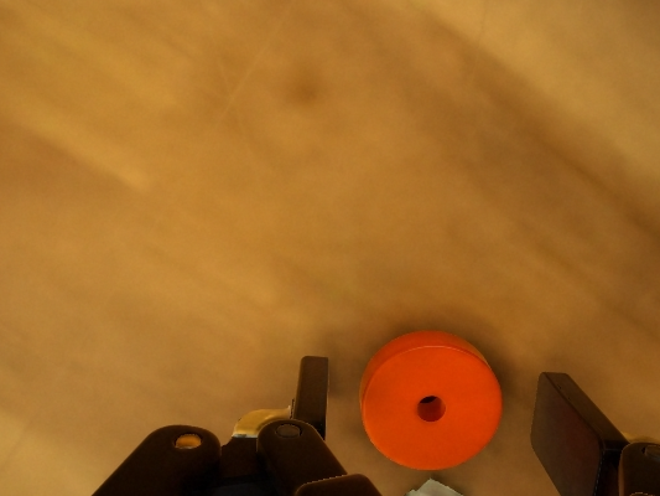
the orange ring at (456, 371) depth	16.0 cm.
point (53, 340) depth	16.8 cm.
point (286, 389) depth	17.3 cm.
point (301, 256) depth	16.3 cm.
